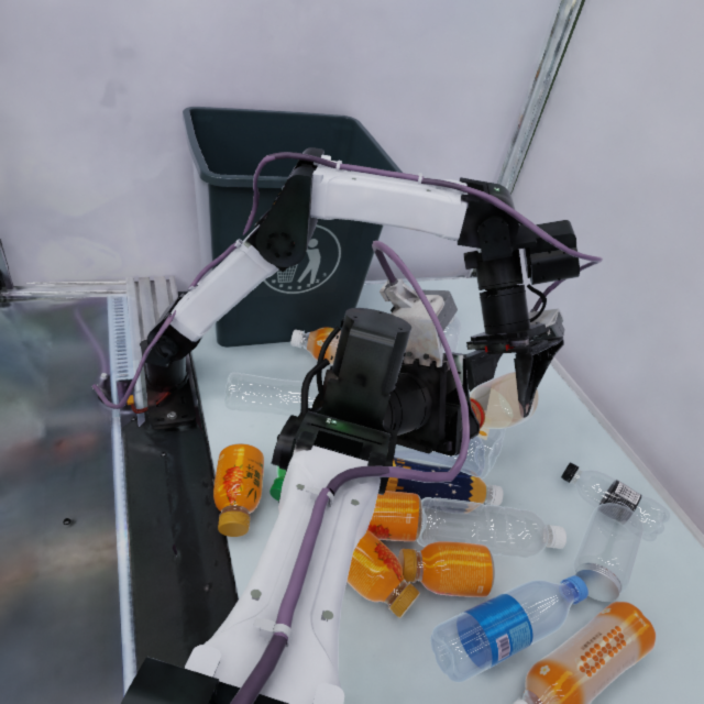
* **nearer item, the blue plastic bottle at (496,627) vs the clear plastic container at (617,545):** the blue plastic bottle
* **the orange plastic bottle at (603,660) depth (from camera):** 636 millimetres
* **the point at (118,380) minus the point at (430,211) depth:** 271 millimetres
* **lens-to-point at (421,196) distance:** 631 millimetres
* **the point at (387,273) distance to camera:** 521 millimetres
